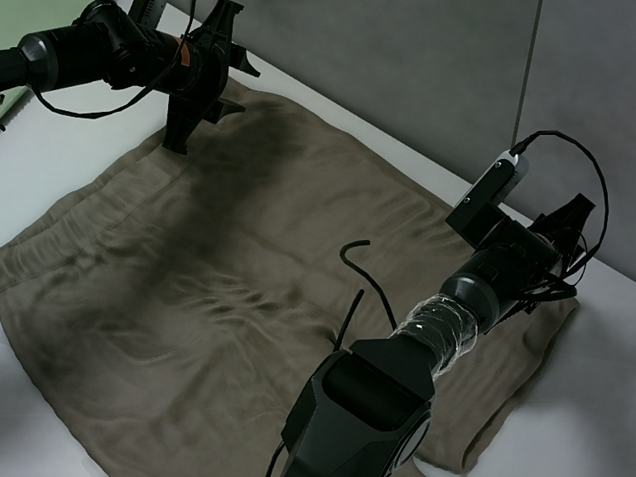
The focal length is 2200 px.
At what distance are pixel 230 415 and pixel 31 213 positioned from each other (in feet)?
1.031

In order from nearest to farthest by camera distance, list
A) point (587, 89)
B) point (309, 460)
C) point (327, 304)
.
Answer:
1. point (309, 460)
2. point (587, 89)
3. point (327, 304)

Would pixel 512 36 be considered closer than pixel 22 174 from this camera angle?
Yes

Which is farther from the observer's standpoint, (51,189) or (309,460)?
(51,189)

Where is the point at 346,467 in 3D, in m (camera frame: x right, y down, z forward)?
(0.023, 0.183, 1.762)

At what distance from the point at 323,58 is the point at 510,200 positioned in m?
0.249

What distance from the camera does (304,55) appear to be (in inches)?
92.67

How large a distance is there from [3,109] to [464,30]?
0.516 metres

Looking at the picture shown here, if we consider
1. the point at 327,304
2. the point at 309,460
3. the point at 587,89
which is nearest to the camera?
the point at 309,460

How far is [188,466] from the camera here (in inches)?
84.31

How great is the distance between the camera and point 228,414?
7.124 ft

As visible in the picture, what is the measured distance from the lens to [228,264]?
2.256 meters

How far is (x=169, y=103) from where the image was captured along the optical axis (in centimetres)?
225.1

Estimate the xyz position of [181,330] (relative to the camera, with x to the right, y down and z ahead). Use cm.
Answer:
(-13.7, 9.2, 221.3)

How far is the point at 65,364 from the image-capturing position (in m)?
2.189

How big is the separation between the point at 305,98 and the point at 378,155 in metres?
0.106

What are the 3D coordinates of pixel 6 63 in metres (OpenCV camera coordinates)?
(-0.287, -0.161, 2.023)

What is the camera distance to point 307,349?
2.188 m

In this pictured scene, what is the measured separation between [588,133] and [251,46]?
43.9cm

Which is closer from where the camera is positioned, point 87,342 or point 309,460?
point 309,460

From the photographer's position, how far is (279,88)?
2.377 metres

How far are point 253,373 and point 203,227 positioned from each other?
0.175 m

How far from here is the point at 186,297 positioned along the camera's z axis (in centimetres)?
223.3
